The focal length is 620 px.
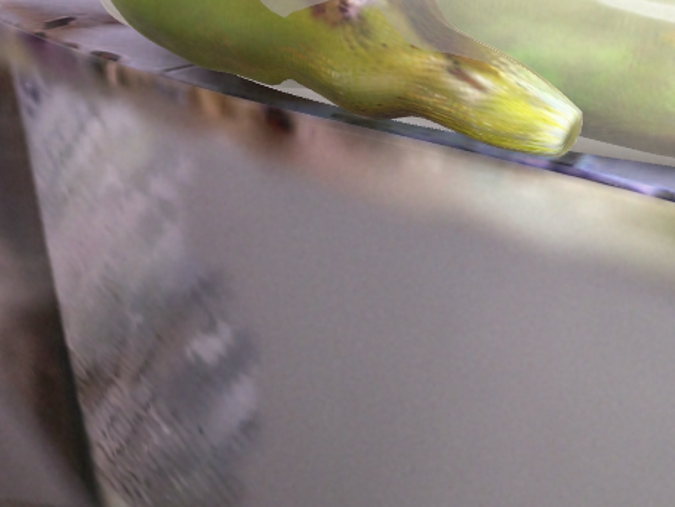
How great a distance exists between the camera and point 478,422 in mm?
202

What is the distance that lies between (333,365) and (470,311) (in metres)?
0.068

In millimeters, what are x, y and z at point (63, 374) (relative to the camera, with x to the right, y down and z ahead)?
(-172, 76, 387)

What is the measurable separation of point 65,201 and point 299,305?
14.3 centimetres

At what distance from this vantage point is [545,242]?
0.162 m

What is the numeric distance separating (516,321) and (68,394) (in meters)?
0.322

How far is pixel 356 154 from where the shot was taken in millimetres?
187

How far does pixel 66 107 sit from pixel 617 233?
22.6 cm

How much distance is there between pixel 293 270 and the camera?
0.224 metres

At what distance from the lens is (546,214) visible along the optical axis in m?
0.159

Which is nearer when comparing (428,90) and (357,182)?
(428,90)

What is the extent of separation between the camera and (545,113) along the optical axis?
0.135m

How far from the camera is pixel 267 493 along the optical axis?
29.9cm

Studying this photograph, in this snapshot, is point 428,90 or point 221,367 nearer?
point 428,90

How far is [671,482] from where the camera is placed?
16.9 cm

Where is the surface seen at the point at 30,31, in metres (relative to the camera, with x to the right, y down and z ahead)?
(-0.131, -0.095, 0.264)

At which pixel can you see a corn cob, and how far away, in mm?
(355,72), 147 mm
